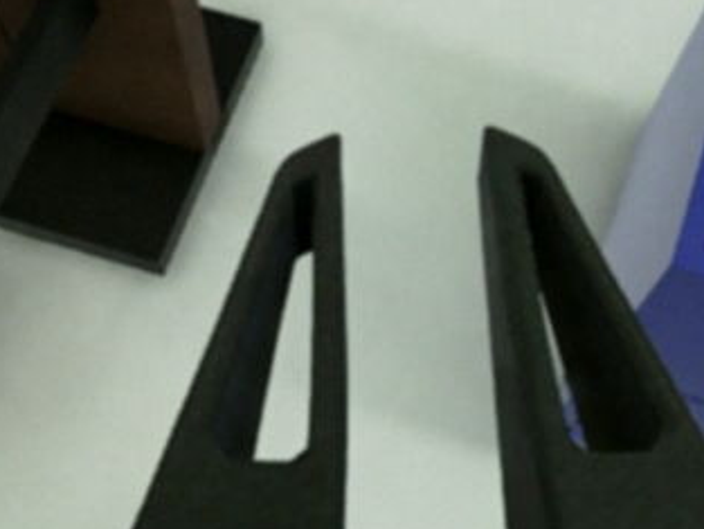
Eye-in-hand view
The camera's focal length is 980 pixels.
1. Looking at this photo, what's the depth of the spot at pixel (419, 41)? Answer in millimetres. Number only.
387
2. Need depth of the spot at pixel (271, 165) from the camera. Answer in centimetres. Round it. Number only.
36
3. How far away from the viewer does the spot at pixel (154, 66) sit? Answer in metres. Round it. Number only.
0.31
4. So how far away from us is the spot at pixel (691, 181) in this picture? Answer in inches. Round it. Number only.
8
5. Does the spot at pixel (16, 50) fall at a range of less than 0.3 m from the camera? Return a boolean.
true
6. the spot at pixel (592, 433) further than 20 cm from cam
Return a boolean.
false
